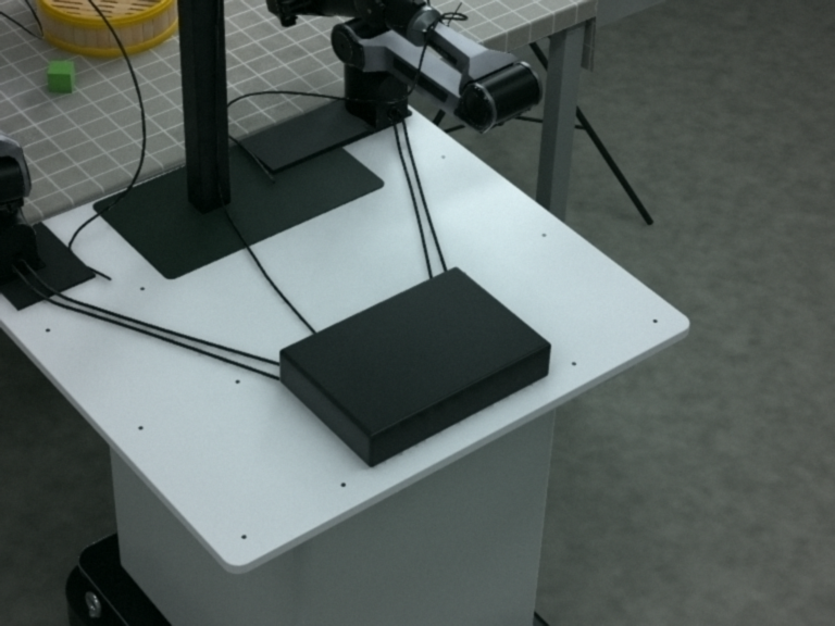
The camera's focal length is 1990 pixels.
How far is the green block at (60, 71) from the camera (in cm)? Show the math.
True span ~ 4.7 cm
Opposite edges: (60, 60), (60, 93)
Apparent span = 93 - 60 = 33 px
Distance from the camera = focal length * true span / apparent span = 1990 * 4.7 / 33 = 283.4 cm
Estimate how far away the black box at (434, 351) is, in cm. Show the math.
True span ~ 28.6 cm
Opposite edges: (314, 415), (511, 312)
Apparent span = sqrt((511 - 314)**2 + (415 - 312)**2) = 222 px
Distance from the camera = focal length * true span / apparent span = 1990 * 28.6 / 222 = 256.4 cm
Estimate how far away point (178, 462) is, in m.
2.34
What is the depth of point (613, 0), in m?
4.46
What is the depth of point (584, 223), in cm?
393.0
